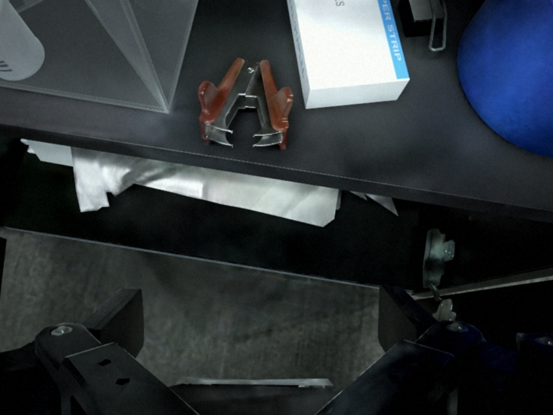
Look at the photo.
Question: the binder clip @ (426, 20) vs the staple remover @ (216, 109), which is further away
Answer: The binder clip

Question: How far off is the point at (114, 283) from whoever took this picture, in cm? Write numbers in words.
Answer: Sixty-seven centimetres

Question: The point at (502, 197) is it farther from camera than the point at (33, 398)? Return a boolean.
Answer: True

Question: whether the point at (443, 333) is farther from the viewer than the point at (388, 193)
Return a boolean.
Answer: False

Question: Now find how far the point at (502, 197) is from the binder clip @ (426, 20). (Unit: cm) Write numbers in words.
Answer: Eleven centimetres

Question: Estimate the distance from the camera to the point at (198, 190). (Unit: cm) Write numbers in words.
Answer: Fifty-six centimetres

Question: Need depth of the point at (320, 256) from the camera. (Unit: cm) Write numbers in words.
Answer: Fifty-seven centimetres

